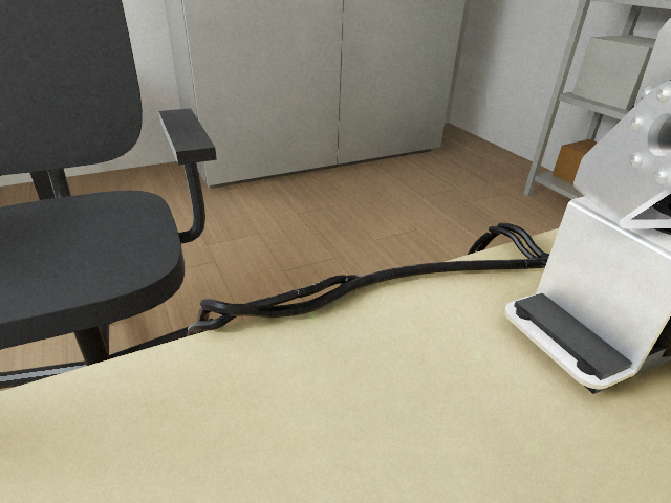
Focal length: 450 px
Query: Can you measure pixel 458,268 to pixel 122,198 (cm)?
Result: 104.9
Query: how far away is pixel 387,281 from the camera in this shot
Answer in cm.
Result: 25.5
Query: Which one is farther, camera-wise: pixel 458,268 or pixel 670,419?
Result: pixel 458,268
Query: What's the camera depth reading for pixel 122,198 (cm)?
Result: 111.3
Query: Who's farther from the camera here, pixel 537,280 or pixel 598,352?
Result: pixel 537,280
